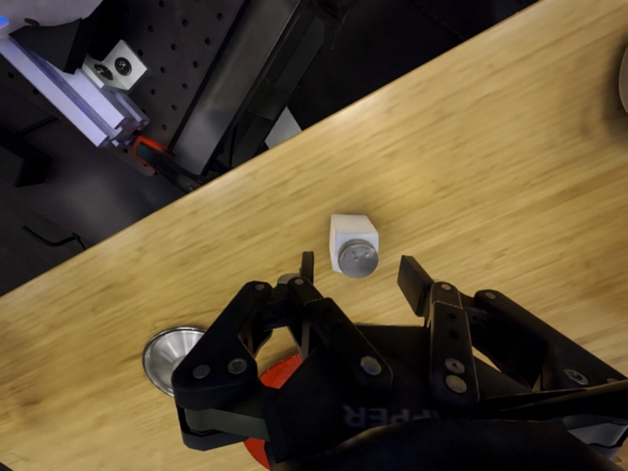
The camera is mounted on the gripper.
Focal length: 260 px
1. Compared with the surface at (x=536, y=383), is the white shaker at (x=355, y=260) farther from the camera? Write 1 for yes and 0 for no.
1
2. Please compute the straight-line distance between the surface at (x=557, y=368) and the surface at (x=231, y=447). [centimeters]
43.8cm.
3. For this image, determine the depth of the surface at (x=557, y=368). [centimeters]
8.2cm.
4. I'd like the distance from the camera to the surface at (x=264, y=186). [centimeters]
23.8cm.
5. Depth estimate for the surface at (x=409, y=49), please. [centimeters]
89.5cm.
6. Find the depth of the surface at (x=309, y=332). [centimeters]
10.2cm.
